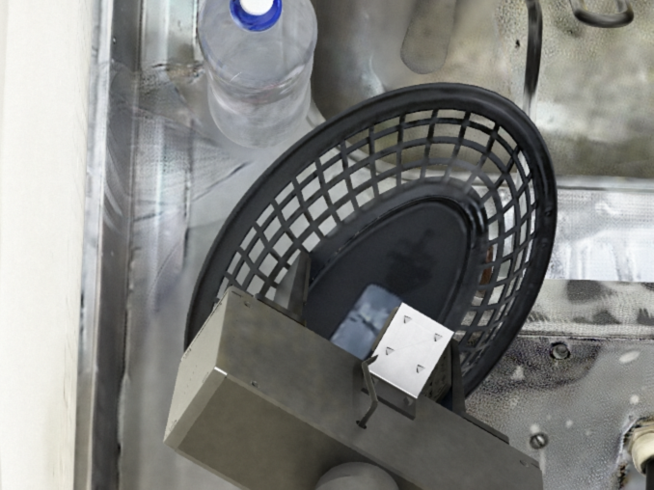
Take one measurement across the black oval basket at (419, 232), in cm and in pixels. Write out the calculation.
Actual size ≈ 15.8 cm
Edges: (236, 204), (551, 256)
Size in the image = sqrt((551 - 236)^2 + (256 - 204)^2) = 319 px
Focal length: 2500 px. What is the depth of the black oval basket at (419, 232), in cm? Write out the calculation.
Depth = focal length * actual size / size in the image = 2500 * 15.8 / 319 = 123.8 cm
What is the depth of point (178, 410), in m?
1.051
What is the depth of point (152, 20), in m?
1.429
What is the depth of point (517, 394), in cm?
129.9
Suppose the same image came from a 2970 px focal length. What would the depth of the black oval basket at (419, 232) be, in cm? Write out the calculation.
Depth = focal length * actual size / size in the image = 2970 * 15.8 / 319 = 147.1 cm
